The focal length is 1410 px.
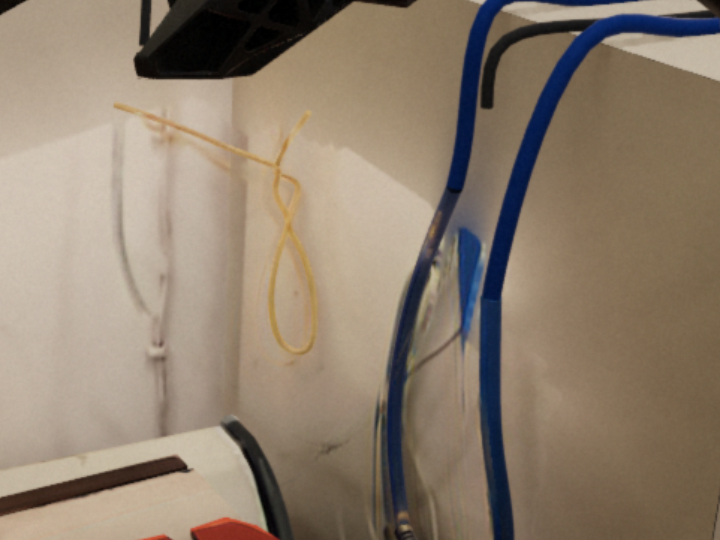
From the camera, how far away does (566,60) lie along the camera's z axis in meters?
0.70

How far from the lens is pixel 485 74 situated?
0.71m

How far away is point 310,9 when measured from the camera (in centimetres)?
31.8

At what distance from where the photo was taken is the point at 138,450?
88.1 cm

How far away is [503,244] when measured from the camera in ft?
2.37

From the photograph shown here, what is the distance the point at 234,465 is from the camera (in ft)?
2.89
